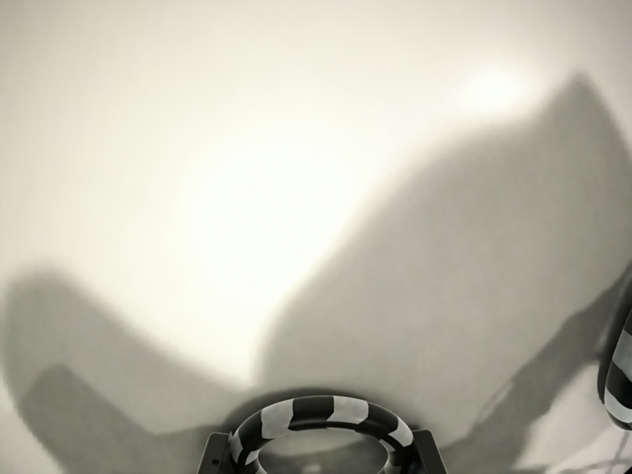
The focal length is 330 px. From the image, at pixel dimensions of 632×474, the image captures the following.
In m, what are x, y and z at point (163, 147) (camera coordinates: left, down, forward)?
(0.038, -0.022, 0.073)

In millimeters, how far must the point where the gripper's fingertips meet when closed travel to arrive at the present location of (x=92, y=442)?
102

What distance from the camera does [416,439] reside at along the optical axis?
85mm

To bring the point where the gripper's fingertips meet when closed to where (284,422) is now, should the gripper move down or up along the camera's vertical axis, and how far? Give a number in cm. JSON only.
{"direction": "up", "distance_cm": 2.2}

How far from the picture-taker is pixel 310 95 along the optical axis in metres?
0.070

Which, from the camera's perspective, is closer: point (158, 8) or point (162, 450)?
point (158, 8)

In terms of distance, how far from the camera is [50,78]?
0.218 ft

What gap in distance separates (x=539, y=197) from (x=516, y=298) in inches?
1.17

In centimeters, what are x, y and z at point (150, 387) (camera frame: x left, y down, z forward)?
(5.4, 4.9, 9.0)

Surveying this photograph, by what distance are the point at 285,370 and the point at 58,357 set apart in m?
0.086

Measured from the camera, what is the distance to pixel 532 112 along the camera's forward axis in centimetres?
7.0

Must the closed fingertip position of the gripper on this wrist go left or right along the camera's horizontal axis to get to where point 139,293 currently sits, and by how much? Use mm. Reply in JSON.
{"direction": "left", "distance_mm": 52}

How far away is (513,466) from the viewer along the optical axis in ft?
0.340

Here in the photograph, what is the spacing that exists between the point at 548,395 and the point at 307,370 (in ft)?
0.310

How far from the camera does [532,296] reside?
8.3cm

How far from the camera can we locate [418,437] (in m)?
0.085

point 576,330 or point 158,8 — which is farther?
point 576,330

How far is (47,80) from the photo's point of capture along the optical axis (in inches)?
2.62

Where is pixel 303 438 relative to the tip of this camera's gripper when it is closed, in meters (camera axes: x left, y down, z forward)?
(0.007, -0.005, -0.002)

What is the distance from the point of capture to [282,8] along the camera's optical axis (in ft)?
0.213

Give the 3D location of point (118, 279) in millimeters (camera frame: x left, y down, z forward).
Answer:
(56, 12, 81)

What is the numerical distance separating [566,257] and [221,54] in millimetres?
111

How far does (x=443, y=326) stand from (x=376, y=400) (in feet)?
0.101

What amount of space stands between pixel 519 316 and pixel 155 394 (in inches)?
4.64

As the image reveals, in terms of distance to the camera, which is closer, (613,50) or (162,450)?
(613,50)
